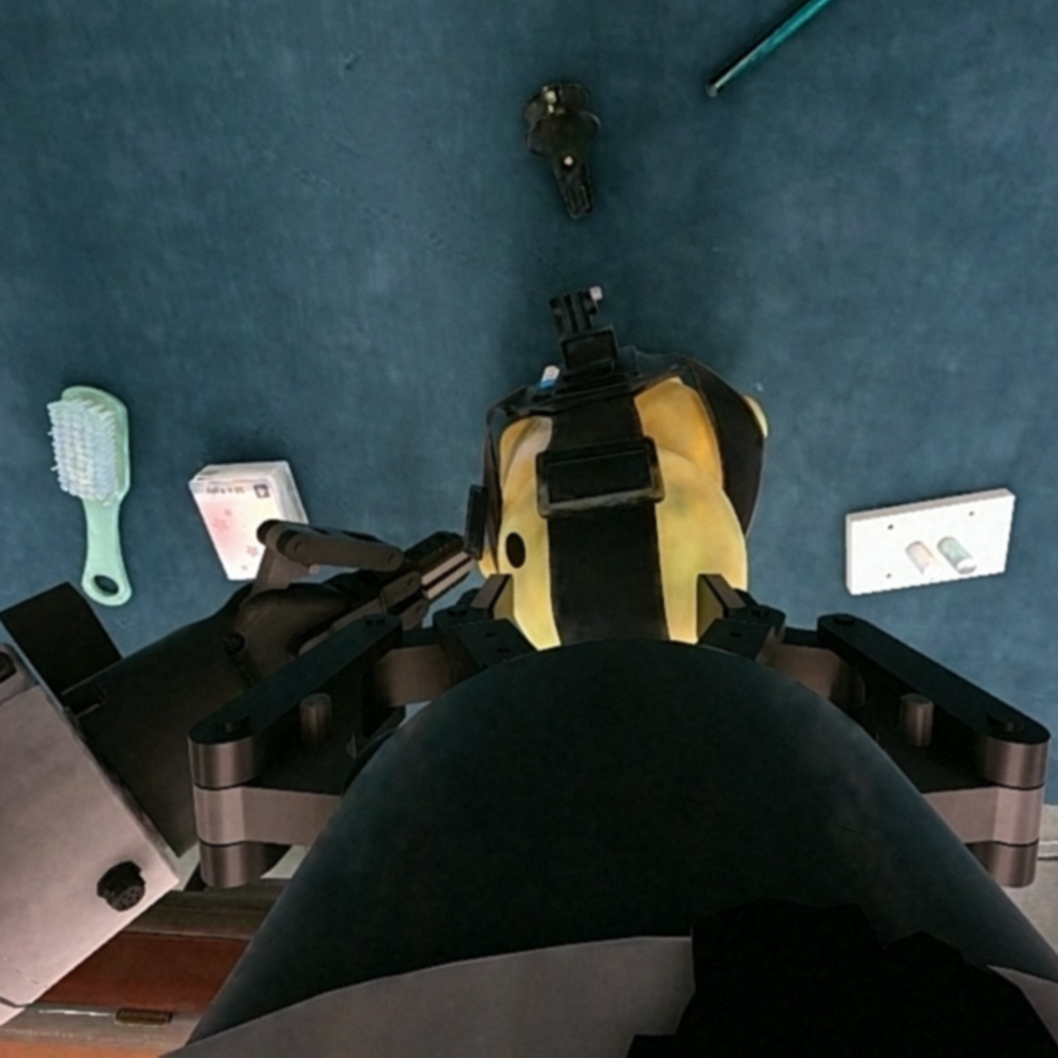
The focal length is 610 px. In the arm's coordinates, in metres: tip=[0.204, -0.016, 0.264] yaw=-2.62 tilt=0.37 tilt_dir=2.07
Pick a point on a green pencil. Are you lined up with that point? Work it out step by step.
Green pencil: pixel (756, 52)
Spot straight below the gripper: (600, 398)
Gap right in the image: about 0.069 m
Gap up in the image: about 0.167 m
Image right, in the arm's axes = (cos(yaw), sin(yaw)) = (cos(-2.62), sin(-2.62)) = (-0.867, -0.498)
Image up, in the arm's axes = (-sin(yaw), cos(yaw)) = (0.498, -0.867)
Move = gap right * image right + gap up * image up = 0.069 * (-0.867, -0.498) + 0.167 * (0.498, -0.867) = (0.023, -0.179) m
New position = tip + move = (0.204, -0.016) + (0.023, -0.179) = (0.227, -0.195) m
Length of the move = sqrt(0.023^2 + (-0.179)^2) = 0.180 m
Lined up (within 0.02 m)? 0.180 >= 0.02, so no
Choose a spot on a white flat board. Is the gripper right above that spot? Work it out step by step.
White flat board: pixel (896, 543)
Spot straight below the gripper: (600, 398)
Gap right in the image: about 0.192 m
Gap up in the image: about -0.096 m
Image right, in the arm's axes = (cos(yaw), sin(yaw)) = (cos(-2.62), sin(-2.62)) = (-0.867, -0.498)
Image up, in the arm's axes = (-sin(yaw), cos(yaw)) = (0.498, -0.867)
Move = gap right * image right + gap up * image up = 0.192 * (-0.867, -0.498) + (-0.096) * (0.498, -0.867) = (-0.214, -0.012) m
New position = tip + move = (0.204, -0.016) + (-0.214, -0.012) = (-0.010, -0.028) m
Length of the move = sqrt((-0.214)^2 + (-0.012)^2) = 0.214 m
Lined up (within 0.02 m)? 0.214 >= 0.02, so no
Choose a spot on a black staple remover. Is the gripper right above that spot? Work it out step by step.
Black staple remover: pixel (564, 137)
Spot straight below the gripper: (600, 398)
Gap right in the image: about -0.017 m
Gap up in the image: about 0.133 m
Image right, in the arm's axes = (cos(yaw), sin(yaw)) = (cos(-2.62), sin(-2.62)) = (-0.867, -0.498)
Image up, in the arm's axes = (-sin(yaw), cos(yaw)) = (0.498, -0.867)
Move = gap right * image right + gap up * image up = -0.017 * (-0.867, -0.498) + 0.133 * (0.498, -0.867) = (0.081, -0.107) m
New position = tip + move = (0.204, -0.016) + (0.081, -0.107) = (0.285, -0.123) m
Length of the move = sqrt(0.081^2 + (-0.107)^2) = 0.134 m
Lined up (within 0.02 m)? 0.134 >= 0.02, so no
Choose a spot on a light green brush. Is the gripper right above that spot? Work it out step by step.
Light green brush: pixel (81, 453)
Spot straight below the gripper: (600, 398)
Gap right in the image: about -0.308 m
Gap up in the image: about -0.028 m
Image right, in the arm's axes = (cos(yaw), sin(yaw)) = (cos(-2.62), sin(-2.62)) = (-0.867, -0.498)
Image up, in the arm's axes = (-sin(yaw), cos(yaw)) = (0.498, -0.867)
Move = gap right * image right + gap up * image up = -0.308 * (-0.867, -0.498) + (-0.028) * (0.498, -0.867) = (0.253, 0.178) m
New position = tip + move = (0.204, -0.016) + (0.253, 0.178) = (0.457, 0.162) m
Length of the move = sqrt(0.253^2 + 0.178^2) = 0.309 m
Lined up (within 0.02 m)? 0.309 >= 0.02, so no
